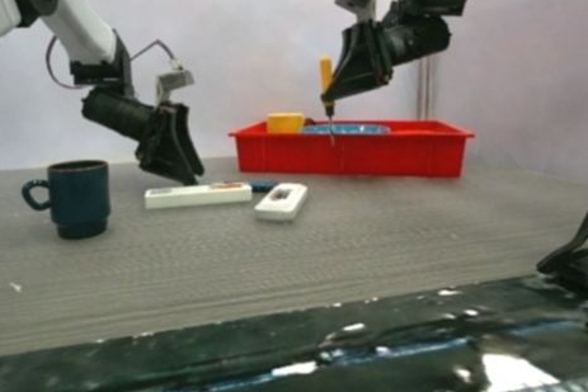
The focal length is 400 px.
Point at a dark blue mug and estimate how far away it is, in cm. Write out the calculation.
Pixel: (79, 188)
Endpoints: (64, 162), (69, 239)
Span in the image = √((69 - 64)² + (239 - 162)²) = 77 px
Real span ≈ 9.2 cm
Depth = focal length × real span / span in the image = 400 × 9.2 / 77 = 47.8 cm
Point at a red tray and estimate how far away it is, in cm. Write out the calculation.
Pixel: (445, 149)
Endpoints: (236, 149), (464, 149)
Span in the image = 464 - 236 = 228 px
Real span ≈ 40.7 cm
Depth = focal length × real span / span in the image = 400 × 40.7 / 228 = 71.4 cm
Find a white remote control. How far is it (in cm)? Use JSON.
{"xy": [281, 209], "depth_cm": 48.7}
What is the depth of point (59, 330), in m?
0.279
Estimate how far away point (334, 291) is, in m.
0.325
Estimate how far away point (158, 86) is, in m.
0.606
